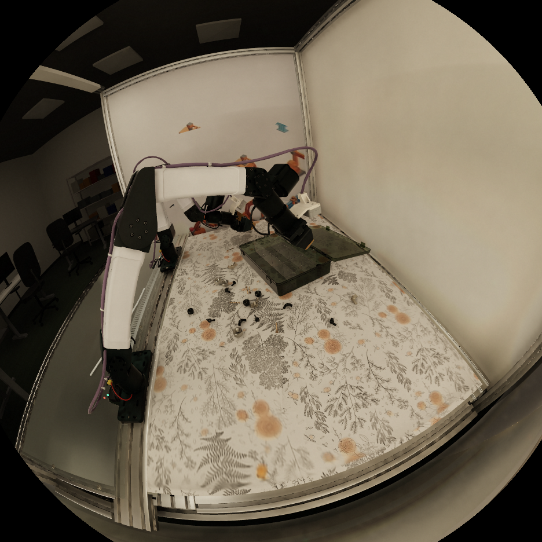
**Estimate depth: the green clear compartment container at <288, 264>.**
Around 0.665 m

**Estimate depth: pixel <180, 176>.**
Around 0.311 m

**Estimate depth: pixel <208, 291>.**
Around 0.675 m

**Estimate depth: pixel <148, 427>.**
Around 0.313 m

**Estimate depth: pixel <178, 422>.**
Around 0.329 m

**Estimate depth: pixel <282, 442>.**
Around 0.288 m

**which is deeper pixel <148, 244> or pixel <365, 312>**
Pixel <365, 312>

